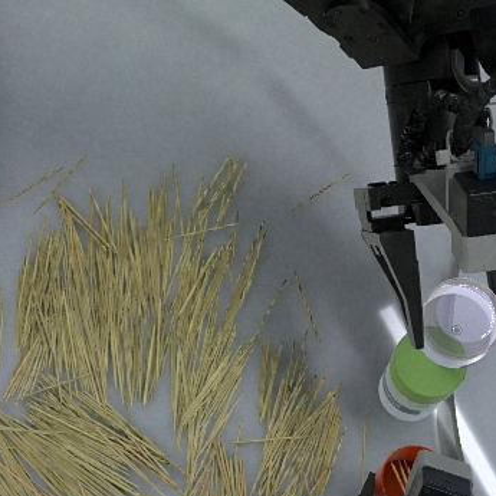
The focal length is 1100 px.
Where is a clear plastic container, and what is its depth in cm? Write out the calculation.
Position in the image: (466, 325)
Edge pixels: (461, 367), (464, 277)
Size in the image = sqrt((464 - 461)^2 + (367 - 277)^2) = 90 px
Real size ≈ 5.6 cm
Distance = focal length * real size / size in the image = 1100 * 5.6 / 90 = 68.4 cm
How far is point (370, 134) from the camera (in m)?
0.87
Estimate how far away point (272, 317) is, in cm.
80.7
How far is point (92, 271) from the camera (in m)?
0.79
